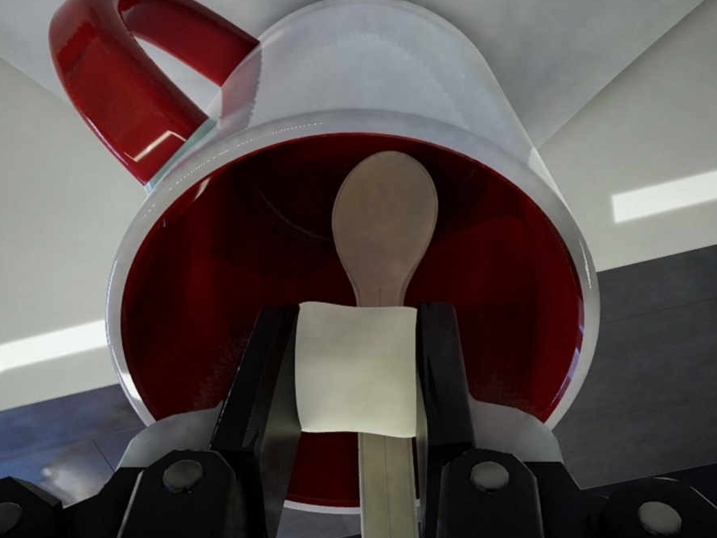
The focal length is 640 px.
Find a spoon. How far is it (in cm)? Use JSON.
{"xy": [391, 210], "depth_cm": 20.3}
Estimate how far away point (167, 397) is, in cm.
13.4
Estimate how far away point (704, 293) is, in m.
1.278
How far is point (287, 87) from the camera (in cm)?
11.8
